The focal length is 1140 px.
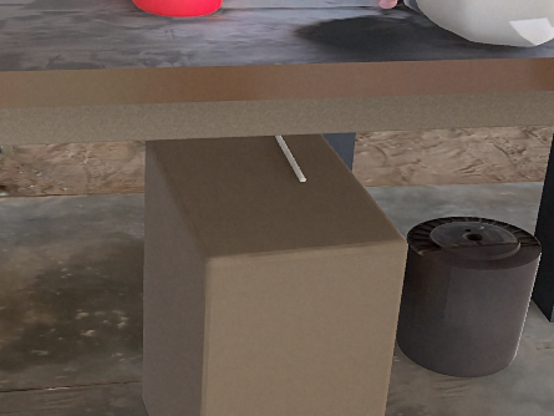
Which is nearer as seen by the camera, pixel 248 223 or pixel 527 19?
pixel 527 19

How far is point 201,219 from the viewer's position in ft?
5.365

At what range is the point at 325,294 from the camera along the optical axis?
161.6cm

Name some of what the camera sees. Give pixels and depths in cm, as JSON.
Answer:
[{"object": "brown box", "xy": [295, 374], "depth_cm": 166.7}, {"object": "dark grey cylinder", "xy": [478, 320], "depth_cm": 218.4}]

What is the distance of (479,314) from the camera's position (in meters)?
2.176

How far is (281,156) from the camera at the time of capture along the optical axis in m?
1.847

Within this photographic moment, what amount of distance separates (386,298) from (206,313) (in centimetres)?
26.9

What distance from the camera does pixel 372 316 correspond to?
1.660 meters

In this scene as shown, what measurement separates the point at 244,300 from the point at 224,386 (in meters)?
0.145

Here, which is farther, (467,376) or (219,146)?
(467,376)

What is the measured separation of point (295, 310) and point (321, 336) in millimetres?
67

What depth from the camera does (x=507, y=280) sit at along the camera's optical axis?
2148mm

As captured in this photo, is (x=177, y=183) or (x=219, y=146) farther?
(x=219, y=146)

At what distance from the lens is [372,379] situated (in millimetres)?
1715

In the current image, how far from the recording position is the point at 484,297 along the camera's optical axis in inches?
84.86

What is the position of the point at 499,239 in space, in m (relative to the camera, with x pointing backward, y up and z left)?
(-2.233, -0.062, -0.435)

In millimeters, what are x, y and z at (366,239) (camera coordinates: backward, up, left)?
(-1615, -45, -127)

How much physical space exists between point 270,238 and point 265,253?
0.042 m
